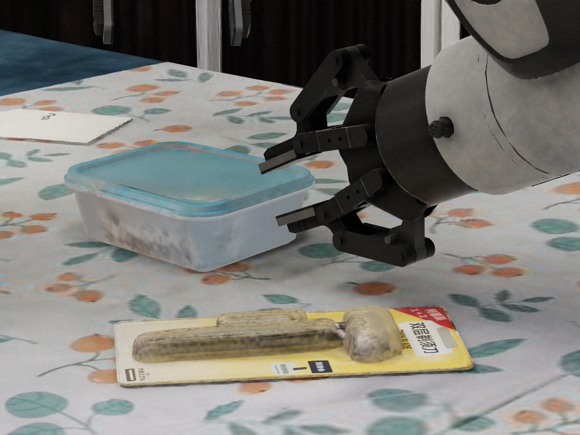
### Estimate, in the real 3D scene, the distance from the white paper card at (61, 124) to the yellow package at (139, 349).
It comes to 547 millimeters.

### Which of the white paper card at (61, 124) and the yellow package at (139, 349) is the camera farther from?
Probably the white paper card.

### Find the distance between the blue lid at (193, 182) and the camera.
About 1207 millimeters.

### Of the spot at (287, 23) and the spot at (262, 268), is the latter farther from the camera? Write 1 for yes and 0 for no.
0

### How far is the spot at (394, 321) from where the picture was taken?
The camera is 1076 millimeters from the spot at (394, 321).

